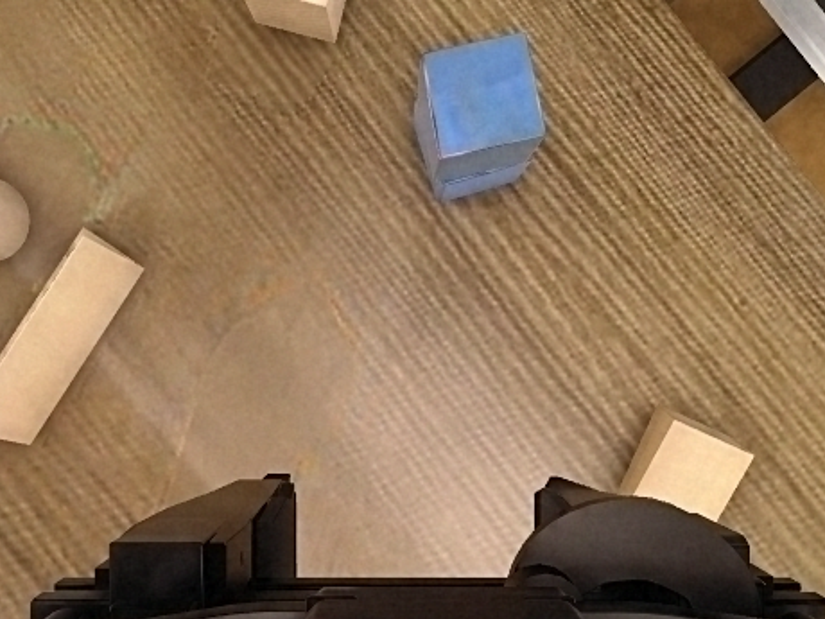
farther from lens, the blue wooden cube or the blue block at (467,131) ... The blue wooden cube.
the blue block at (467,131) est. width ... 3.5 cm.
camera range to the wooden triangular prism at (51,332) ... 24.4 cm.
